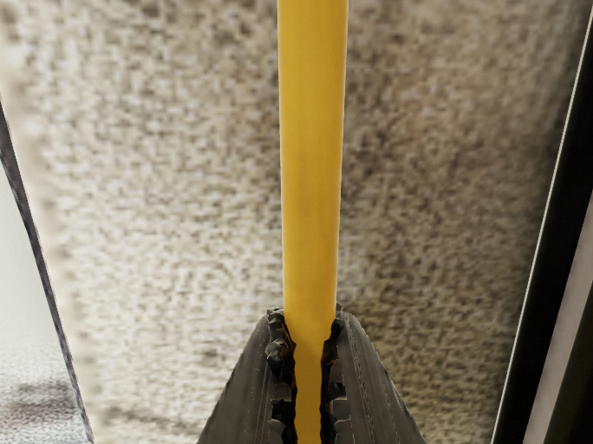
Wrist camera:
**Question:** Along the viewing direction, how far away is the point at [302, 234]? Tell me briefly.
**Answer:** Looks like 8.4 cm.

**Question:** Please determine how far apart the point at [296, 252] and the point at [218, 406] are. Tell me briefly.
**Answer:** 1.8 cm

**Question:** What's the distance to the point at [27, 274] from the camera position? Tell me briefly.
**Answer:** Looks like 25.7 cm.

